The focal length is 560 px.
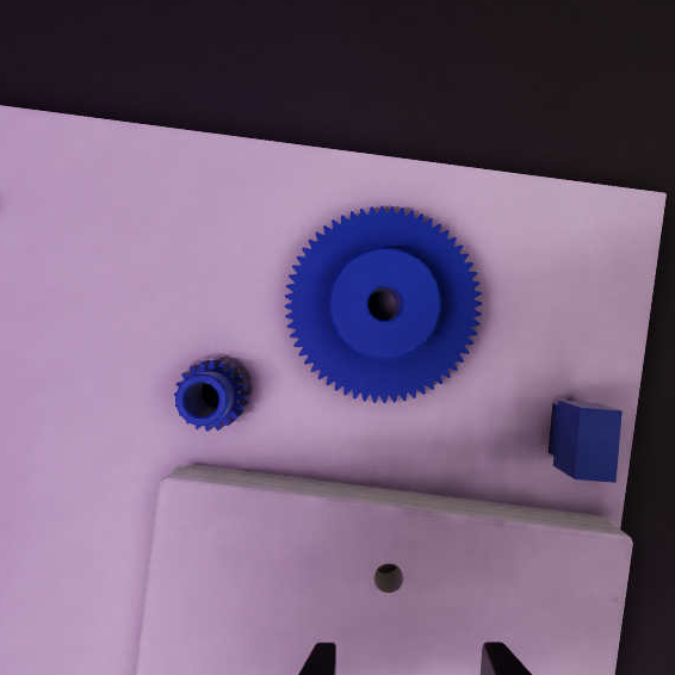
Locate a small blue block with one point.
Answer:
[598, 438]

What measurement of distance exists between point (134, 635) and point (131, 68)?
19.2 centimetres

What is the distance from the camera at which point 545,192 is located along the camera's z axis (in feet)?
0.613

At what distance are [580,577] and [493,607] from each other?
29mm

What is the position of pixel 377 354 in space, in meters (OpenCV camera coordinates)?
(0.012, 0.005, 0.168)

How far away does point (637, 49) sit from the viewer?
19.2 cm

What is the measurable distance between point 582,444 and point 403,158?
10.9cm

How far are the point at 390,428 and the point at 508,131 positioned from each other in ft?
0.360

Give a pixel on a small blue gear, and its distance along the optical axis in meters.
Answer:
(194, 403), 0.179 meters

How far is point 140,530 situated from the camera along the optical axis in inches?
7.50

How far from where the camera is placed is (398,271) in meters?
0.168

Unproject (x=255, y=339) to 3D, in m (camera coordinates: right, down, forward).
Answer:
(-0.027, 0.001, 0.189)

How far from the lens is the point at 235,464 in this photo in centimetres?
19.0

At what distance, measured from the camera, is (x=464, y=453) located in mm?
188

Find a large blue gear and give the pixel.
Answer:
[389, 357]

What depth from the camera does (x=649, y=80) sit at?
19.2 centimetres

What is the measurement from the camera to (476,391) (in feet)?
0.617
